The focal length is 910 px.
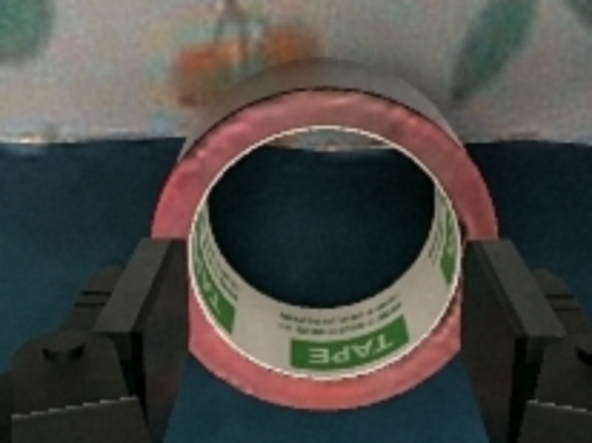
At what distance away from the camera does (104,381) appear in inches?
4.05

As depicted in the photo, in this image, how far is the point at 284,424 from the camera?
32.9 cm

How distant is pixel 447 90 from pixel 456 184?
5.0 centimetres

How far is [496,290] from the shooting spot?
0.13 meters

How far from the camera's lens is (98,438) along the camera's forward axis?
84 millimetres

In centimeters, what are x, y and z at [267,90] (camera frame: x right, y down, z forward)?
(-0.8, -3.6, 24.9)

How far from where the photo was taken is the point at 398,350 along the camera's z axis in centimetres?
26.9

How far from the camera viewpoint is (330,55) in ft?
0.93

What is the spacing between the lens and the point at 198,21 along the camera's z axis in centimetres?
27.9

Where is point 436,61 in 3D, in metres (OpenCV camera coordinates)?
(0.044, -0.050, 0.283)

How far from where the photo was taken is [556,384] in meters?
0.10

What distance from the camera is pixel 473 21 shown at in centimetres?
27.9

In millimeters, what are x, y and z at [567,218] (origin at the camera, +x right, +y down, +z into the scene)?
(90, -1, 302)
